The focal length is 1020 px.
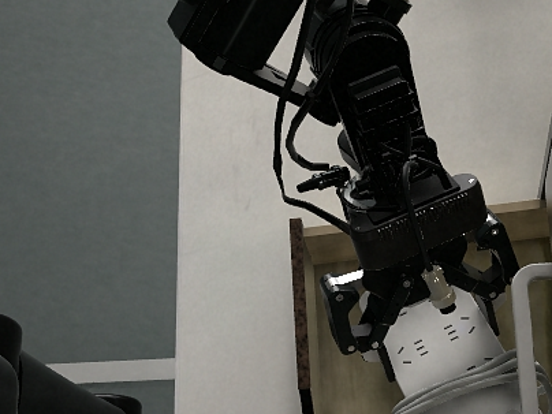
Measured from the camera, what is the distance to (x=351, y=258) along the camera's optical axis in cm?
88.4

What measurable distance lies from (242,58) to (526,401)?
29.9cm

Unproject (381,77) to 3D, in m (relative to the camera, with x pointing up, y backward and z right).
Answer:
(0.081, -0.635, 0.066)

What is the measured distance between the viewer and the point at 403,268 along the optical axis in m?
0.740

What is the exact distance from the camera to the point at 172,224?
5.856 feet

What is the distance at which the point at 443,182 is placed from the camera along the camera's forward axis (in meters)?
0.636

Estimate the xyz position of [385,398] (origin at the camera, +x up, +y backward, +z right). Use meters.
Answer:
(-0.157, -0.833, 0.090)

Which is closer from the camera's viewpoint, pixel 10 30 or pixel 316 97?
pixel 316 97

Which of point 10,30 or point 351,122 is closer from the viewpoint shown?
point 351,122

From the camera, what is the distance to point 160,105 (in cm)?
188.9

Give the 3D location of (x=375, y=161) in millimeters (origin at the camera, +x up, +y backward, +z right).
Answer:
(29, -643, 63)

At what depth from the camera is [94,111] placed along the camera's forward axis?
75.08 inches

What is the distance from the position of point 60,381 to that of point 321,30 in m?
0.549

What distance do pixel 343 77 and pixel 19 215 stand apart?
4.301 feet

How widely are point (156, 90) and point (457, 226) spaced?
132.5cm

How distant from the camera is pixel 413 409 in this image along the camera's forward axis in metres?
0.754

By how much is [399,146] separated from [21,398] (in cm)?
48.7

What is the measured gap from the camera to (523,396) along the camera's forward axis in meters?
0.684

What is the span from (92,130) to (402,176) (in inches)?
53.06

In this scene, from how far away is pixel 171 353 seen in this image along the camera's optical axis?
168.9 centimetres
